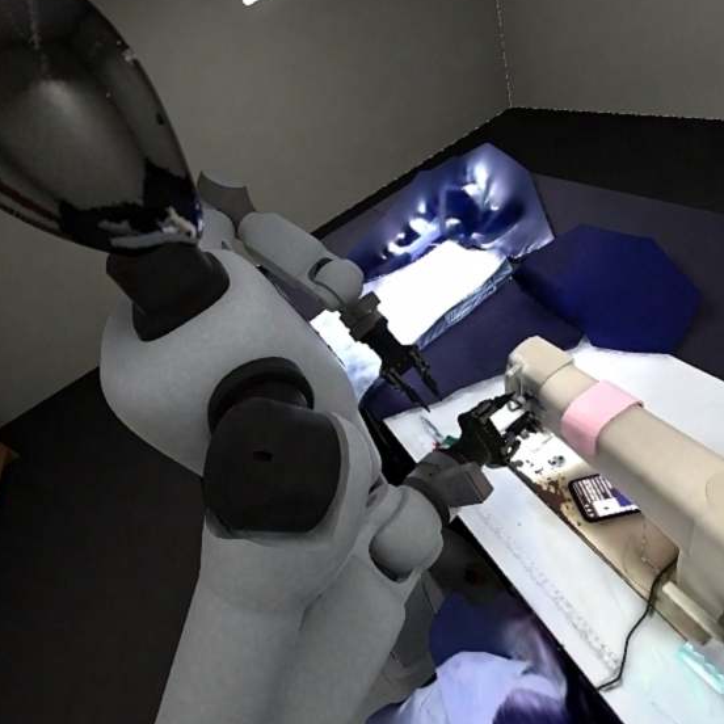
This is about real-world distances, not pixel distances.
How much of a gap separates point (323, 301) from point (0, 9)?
1.895 feet

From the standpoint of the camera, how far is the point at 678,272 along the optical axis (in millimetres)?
984

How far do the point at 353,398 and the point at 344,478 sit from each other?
22.1 cm

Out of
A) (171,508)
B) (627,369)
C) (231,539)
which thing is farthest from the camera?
(171,508)

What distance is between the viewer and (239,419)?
32.0 centimetres

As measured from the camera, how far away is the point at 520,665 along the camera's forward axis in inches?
24.18

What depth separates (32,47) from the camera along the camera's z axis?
276 millimetres

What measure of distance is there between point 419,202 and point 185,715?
1.605 meters

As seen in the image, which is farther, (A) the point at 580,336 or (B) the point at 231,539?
(A) the point at 580,336

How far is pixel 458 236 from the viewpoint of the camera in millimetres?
1419

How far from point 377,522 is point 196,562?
1.710 m

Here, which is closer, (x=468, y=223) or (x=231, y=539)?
(x=231, y=539)

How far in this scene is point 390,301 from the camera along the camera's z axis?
1.292 metres

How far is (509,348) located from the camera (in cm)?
104.1

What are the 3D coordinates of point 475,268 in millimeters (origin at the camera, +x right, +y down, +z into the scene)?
(319, -266, 1224)

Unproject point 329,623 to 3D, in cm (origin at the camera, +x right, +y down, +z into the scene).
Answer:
(-3.1, 25.0, 41.3)

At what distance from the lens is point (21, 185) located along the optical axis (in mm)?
311

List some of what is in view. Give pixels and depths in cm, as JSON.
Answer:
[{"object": "pink fabric scrap", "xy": [597, 413], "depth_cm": 58.4}]
